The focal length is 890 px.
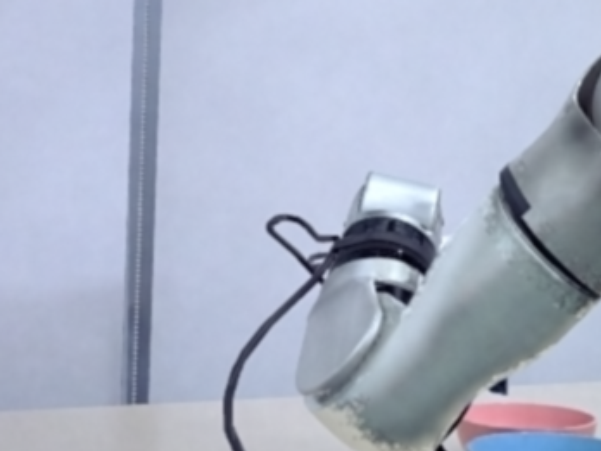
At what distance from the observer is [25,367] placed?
4.208 ft

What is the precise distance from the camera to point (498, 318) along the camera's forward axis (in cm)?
35.4

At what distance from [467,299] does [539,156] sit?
6.4 cm

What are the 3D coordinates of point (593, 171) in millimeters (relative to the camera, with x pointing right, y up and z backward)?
(109, 20, -325)

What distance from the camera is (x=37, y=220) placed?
4.226 feet

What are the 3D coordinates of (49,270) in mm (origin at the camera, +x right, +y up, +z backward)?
(-353, -64, -1295)

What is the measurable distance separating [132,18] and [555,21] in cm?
73.9

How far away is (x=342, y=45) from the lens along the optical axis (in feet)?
4.741

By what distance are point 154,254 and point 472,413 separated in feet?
2.091

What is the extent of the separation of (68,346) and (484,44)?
2.752 feet

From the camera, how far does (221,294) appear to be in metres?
1.386

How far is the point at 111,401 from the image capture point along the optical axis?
133.4cm

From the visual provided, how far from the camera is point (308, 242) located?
1.428 m

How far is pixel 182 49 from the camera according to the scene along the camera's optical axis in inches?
53.80

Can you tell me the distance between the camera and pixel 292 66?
1419 millimetres

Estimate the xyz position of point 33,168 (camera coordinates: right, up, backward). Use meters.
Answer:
(-0.372, 0.080, -1.286)

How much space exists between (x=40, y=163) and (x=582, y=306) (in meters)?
1.058
